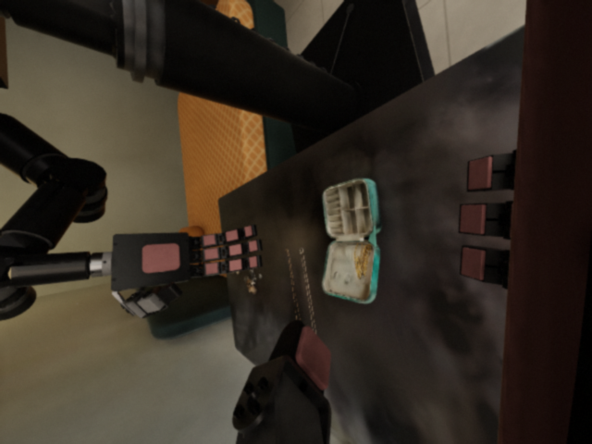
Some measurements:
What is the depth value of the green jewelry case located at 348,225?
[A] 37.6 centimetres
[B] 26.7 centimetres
A
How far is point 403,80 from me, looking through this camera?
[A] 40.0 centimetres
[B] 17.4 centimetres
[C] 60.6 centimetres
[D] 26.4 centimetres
C
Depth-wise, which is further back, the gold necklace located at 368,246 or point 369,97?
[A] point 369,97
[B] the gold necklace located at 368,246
A
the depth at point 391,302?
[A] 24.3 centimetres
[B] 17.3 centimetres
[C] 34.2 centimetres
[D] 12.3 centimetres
C
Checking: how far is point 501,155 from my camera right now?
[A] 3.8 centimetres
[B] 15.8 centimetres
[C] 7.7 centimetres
B
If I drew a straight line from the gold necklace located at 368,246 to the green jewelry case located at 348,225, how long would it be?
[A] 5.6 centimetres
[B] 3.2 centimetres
A
